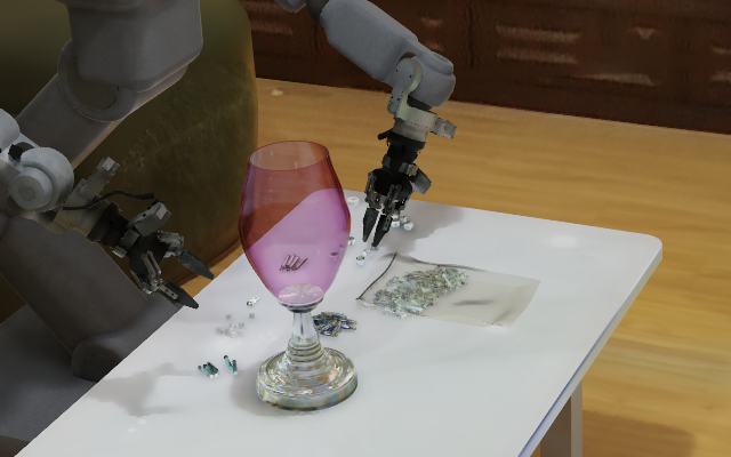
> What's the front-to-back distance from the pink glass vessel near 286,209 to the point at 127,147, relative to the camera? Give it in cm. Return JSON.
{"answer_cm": 134}
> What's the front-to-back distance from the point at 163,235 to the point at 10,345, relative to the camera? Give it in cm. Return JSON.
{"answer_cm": 63}
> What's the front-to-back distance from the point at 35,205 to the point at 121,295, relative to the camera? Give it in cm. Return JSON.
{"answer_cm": 62}
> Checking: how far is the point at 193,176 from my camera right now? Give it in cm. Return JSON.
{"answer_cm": 394}
